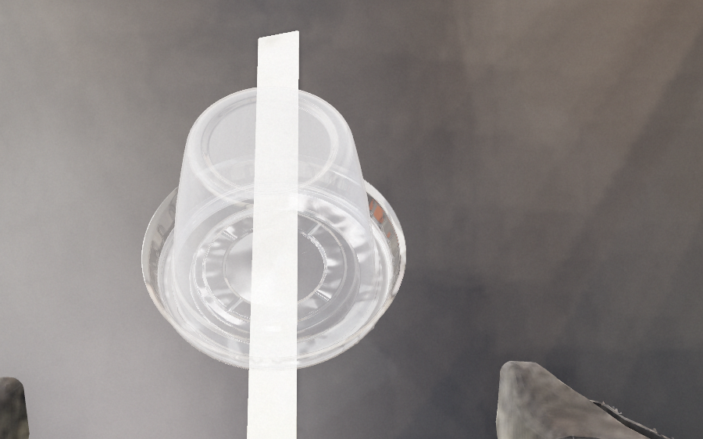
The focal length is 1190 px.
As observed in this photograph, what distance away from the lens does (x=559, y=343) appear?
215 millimetres

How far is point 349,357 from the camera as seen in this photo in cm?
21.2

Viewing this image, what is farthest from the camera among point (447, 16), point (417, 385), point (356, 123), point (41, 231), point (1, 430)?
point (447, 16)

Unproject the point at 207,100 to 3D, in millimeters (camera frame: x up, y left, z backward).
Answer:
(25, 31, -253)

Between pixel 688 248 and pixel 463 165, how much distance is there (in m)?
0.046

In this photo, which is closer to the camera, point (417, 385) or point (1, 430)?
point (1, 430)

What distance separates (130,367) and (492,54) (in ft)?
0.358

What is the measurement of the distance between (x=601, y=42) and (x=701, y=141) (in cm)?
3.4

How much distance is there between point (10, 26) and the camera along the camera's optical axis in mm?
267

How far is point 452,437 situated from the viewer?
7.95 inches

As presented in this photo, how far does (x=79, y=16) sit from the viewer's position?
0.884ft

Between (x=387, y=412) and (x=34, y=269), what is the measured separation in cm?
7.3

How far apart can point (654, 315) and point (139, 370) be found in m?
0.094

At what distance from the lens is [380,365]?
211 mm

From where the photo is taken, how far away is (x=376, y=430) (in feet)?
0.664

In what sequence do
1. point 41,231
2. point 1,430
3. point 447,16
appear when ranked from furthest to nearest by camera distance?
point 447,16, point 41,231, point 1,430

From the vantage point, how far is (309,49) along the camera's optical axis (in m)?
0.264

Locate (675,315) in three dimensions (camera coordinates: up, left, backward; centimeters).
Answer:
(-1.8, -5.9, -21.9)

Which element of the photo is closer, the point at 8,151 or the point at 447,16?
the point at 8,151

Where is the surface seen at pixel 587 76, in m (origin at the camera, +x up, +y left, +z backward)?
(0.031, -0.051, -0.260)

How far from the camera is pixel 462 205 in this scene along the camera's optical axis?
0.235 metres

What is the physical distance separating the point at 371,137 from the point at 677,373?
78mm
